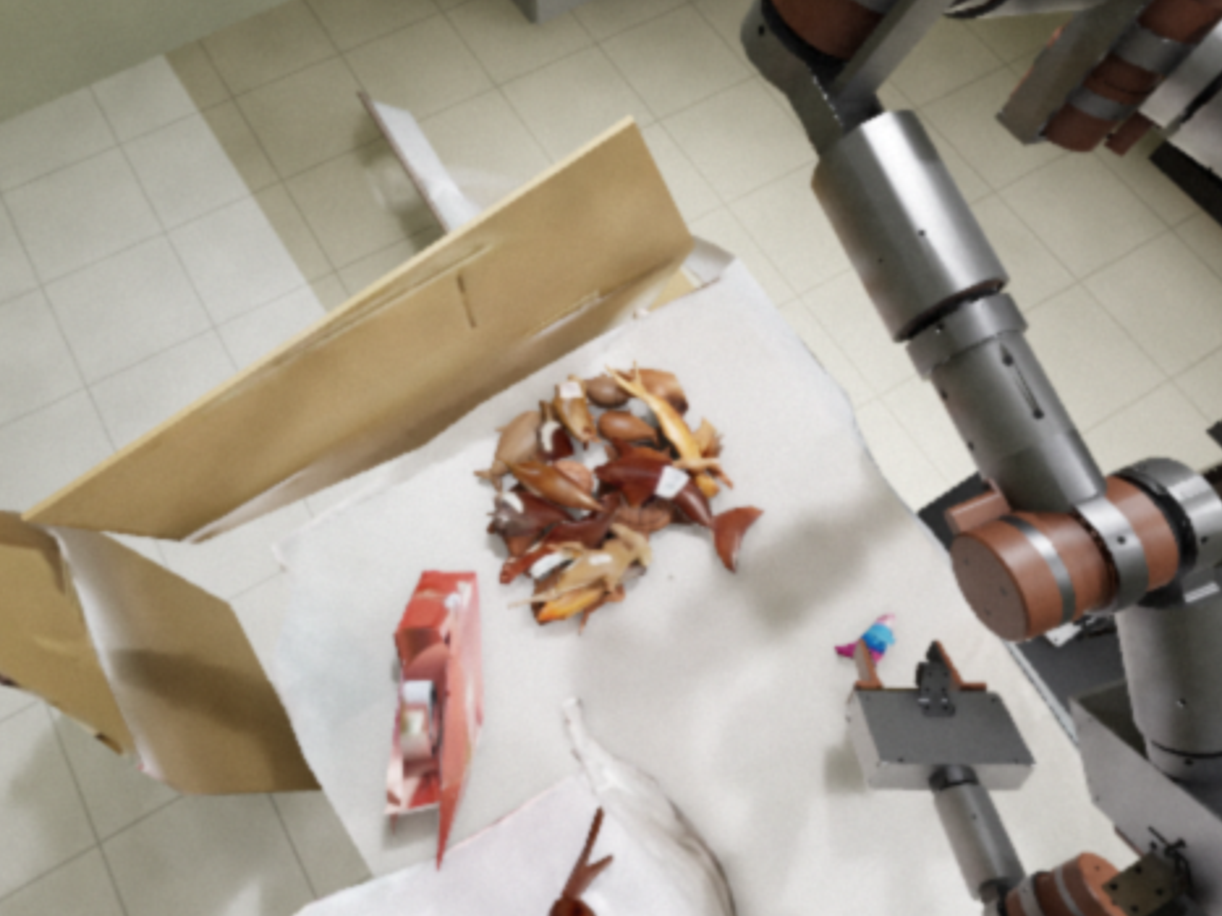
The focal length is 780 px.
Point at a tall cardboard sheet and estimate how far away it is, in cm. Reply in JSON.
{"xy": [508, 283], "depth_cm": 87.3}
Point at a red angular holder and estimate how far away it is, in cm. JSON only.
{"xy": [438, 621], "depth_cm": 85.6}
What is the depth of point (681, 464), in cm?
94.5
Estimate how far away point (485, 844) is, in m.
0.84
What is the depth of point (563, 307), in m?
1.05
